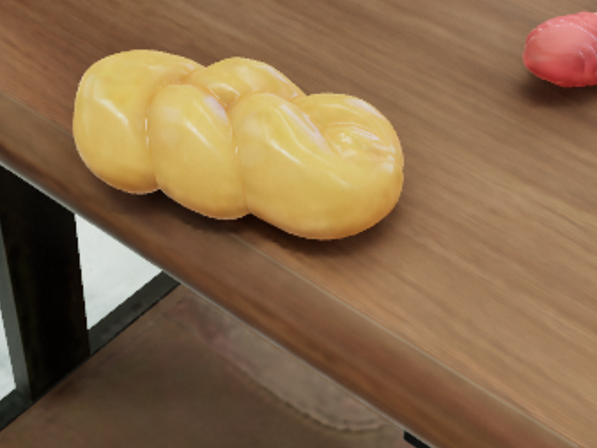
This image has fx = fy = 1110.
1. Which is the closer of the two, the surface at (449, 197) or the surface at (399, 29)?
surface at (449, 197)
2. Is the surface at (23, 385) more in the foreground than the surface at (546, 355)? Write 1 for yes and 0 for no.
0
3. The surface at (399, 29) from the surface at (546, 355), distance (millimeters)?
116
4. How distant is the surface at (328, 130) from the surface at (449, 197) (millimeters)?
38
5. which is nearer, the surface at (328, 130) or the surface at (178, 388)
surface at (328, 130)
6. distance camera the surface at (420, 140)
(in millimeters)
278
